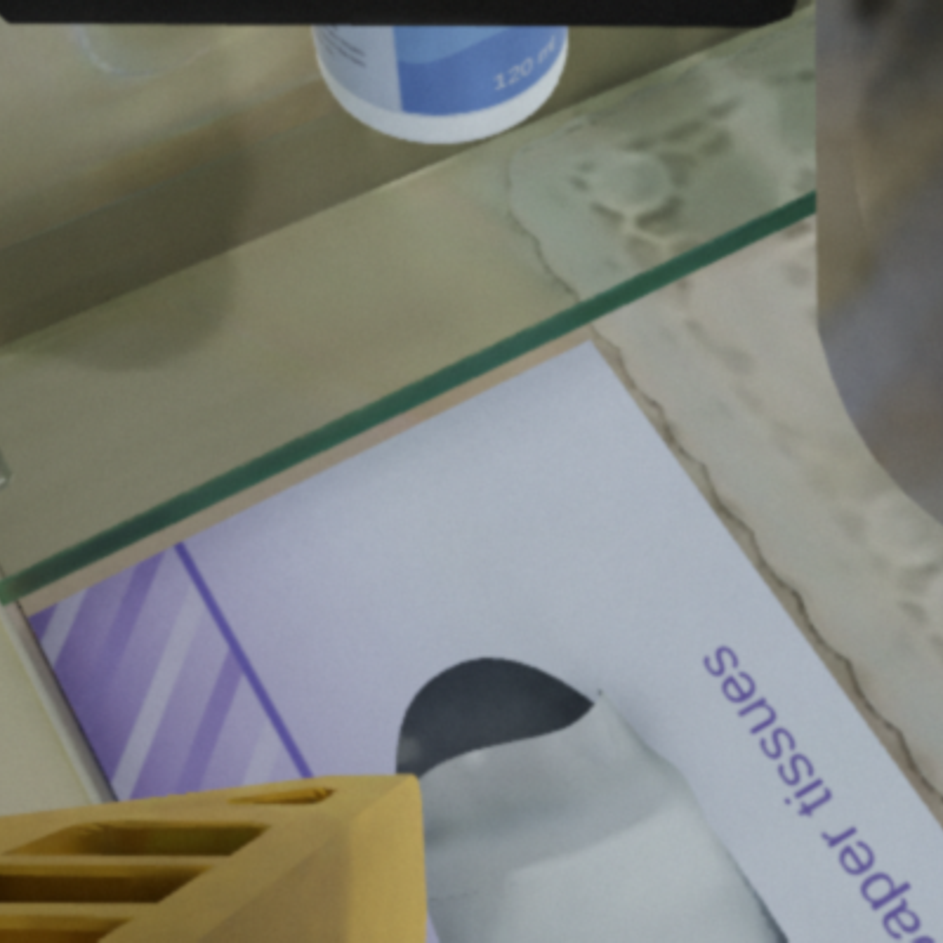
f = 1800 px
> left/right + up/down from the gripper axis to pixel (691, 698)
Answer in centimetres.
left: 1.2, down: 7.0
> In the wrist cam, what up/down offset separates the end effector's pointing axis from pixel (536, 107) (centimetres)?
up: 1.8
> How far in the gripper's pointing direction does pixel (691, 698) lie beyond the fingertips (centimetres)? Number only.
15.6
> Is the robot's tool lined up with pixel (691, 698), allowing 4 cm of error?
No
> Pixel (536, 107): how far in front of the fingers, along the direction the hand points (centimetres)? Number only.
20.7
